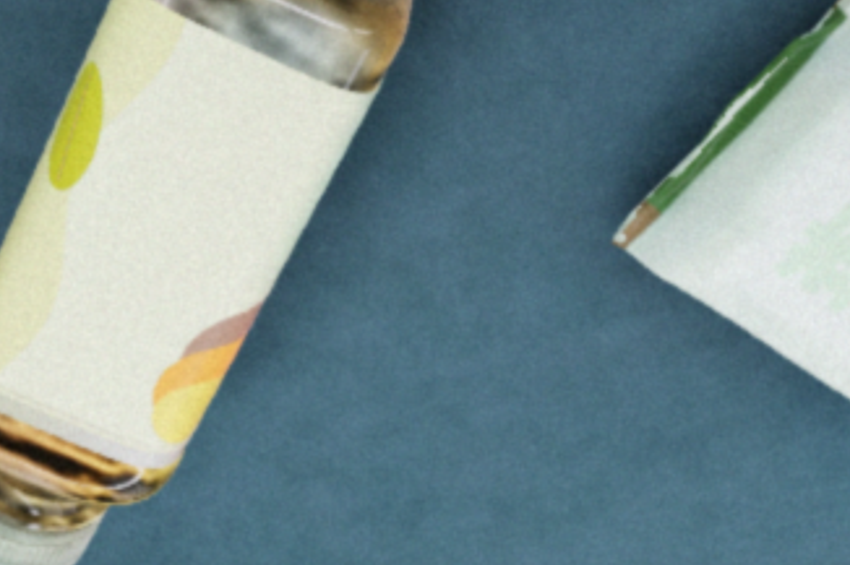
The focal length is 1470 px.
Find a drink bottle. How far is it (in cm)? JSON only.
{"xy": [71, 397], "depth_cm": 33.0}
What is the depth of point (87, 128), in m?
0.305
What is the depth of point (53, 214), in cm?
31.3
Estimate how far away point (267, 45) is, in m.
0.295
